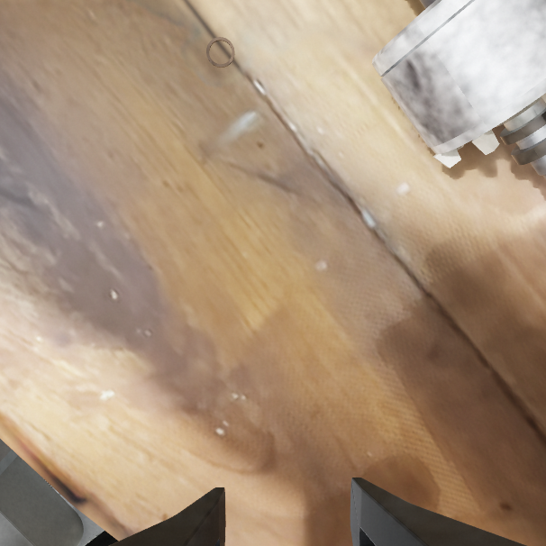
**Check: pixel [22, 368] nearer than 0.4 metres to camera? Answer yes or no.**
yes

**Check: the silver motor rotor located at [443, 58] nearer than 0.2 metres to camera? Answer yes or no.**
yes

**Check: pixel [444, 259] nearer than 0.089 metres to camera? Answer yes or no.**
no

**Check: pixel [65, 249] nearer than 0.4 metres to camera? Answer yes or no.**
yes

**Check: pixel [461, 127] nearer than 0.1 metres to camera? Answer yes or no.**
no

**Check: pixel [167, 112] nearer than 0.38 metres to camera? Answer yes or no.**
yes

